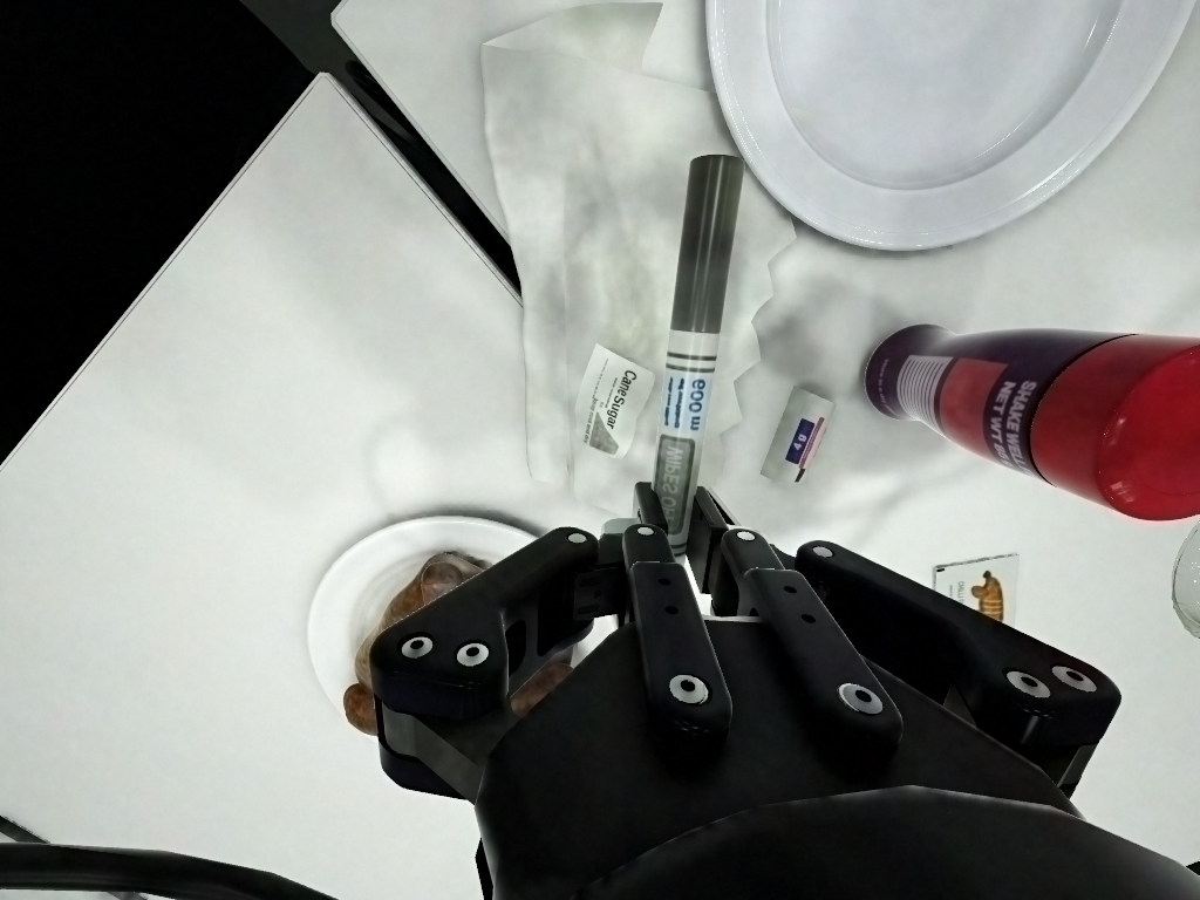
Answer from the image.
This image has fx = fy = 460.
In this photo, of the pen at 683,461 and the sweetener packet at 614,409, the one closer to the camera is the pen.
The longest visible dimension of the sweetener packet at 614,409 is 2 inches.
